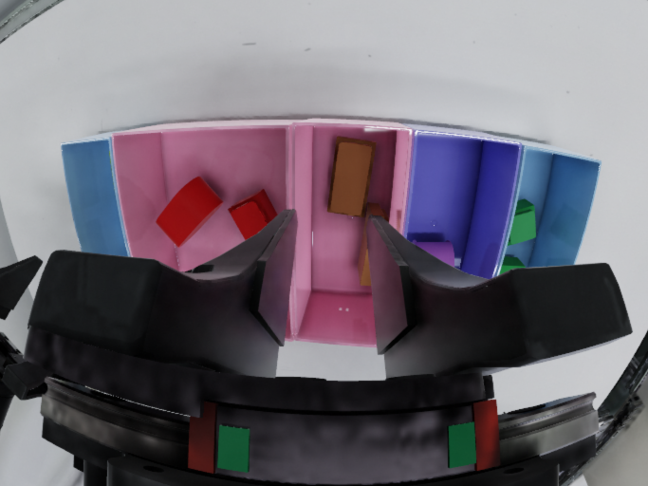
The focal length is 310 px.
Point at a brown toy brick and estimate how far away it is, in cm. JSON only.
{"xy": [342, 184], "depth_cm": 25.1}
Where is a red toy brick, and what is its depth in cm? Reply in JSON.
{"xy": [194, 200], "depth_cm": 24.3}
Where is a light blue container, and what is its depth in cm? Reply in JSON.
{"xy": [81, 168], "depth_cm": 23.6}
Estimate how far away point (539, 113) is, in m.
0.226
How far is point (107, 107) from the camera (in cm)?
26.4
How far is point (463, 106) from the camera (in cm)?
23.4
